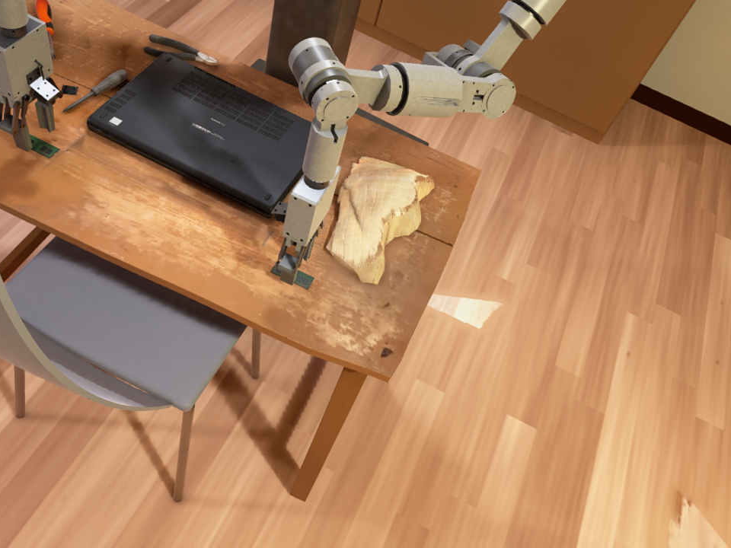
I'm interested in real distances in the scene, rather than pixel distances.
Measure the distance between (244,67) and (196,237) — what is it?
1.550ft

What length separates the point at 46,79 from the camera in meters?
1.108

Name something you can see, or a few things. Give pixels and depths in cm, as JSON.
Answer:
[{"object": "black side cutters", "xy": [198, 56], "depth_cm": 141.7}, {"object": "cream irregular slab", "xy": [394, 207], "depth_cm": 123.6}]

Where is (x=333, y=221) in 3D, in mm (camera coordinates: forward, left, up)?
(1248, 58, 95)

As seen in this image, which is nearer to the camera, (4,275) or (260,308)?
(260,308)

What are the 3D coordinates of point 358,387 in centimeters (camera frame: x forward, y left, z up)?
(121.8, 1.3, -20.3)

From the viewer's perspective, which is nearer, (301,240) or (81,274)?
(301,240)

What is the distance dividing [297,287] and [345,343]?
0.423ft

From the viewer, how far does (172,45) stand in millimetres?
1418

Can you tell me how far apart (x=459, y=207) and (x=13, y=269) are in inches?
44.25

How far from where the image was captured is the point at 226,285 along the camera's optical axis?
111.5cm

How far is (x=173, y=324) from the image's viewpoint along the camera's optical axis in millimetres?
1384

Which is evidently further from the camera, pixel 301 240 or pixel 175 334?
pixel 175 334

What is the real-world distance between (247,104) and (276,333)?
0.503 meters

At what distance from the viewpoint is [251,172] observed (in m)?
1.235

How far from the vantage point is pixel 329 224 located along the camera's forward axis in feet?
4.076

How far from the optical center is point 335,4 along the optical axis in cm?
130.7

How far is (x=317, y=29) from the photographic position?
1.359 meters
